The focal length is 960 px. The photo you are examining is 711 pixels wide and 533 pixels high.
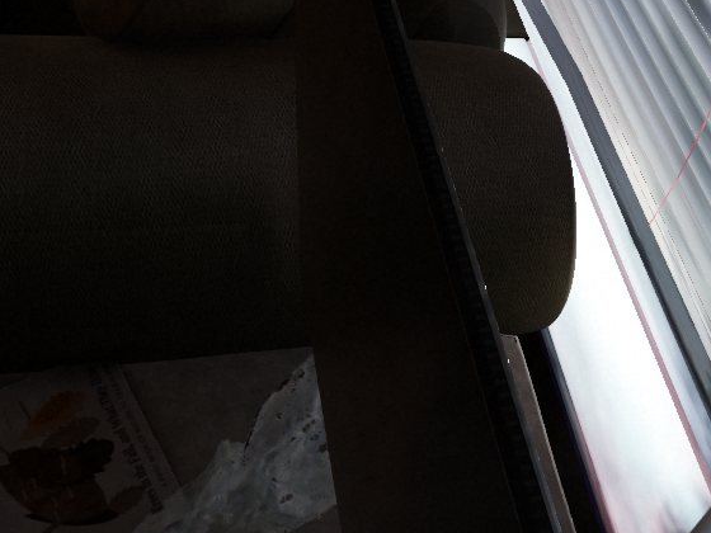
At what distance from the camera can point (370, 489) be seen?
1.223 feet

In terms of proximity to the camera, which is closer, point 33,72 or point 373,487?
point 373,487

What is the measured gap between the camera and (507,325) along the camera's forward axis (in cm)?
74.9

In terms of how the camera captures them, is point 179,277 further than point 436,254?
Yes

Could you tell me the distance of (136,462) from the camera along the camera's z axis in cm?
64.7

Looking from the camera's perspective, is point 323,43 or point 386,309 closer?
point 386,309

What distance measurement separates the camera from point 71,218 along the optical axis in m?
0.628

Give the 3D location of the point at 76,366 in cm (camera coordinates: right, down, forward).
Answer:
(-19.8, 7.1, 69.1)

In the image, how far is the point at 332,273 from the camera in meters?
0.431

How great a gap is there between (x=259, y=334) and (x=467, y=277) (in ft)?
1.668

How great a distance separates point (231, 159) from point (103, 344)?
15.7 centimetres

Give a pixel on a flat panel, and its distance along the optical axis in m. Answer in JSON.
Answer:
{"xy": [442, 372], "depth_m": 0.215}

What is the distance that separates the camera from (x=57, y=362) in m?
0.684

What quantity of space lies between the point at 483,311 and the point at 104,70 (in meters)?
0.549

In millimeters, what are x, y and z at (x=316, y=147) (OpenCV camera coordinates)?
(-18, -54, 440)

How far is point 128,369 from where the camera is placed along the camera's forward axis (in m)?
0.701

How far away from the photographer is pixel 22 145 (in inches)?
24.90

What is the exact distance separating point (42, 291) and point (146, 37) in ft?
0.686
